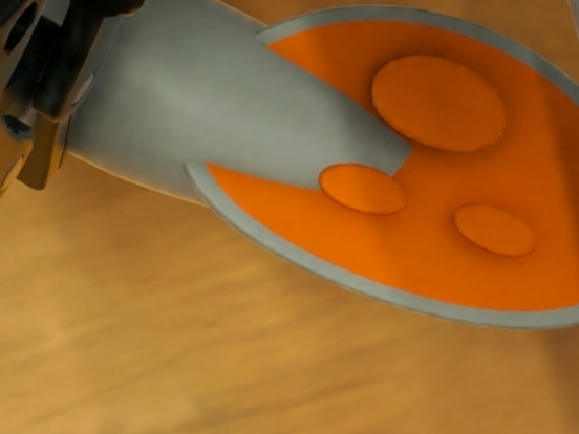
Out of the point at <428, 340> and the point at <258, 234>, which one is the farther away? Answer: point at <428, 340>
From where this photo was taken, how far away is the point at <14, 382>? (Unit: mm) Digits only. Answer: 299
The point at <382, 116> and the point at <428, 340>: distance? (Unit: mm) Digits only. Answer: 103
The point at <539, 351> is how far from the camera? (Unit: mm) Digits only. Answer: 319
Can you tell how far the point at <100, 402> is from the camera? (Unit: mm) Digits only. Answer: 301
The point at <466, 388> is how far from the camera? (Unit: mm) Digits only. Answer: 315
what is distance between the point at <466, 388> and the point at <539, 351>
(Unit: mm) Digits only. Answer: 19
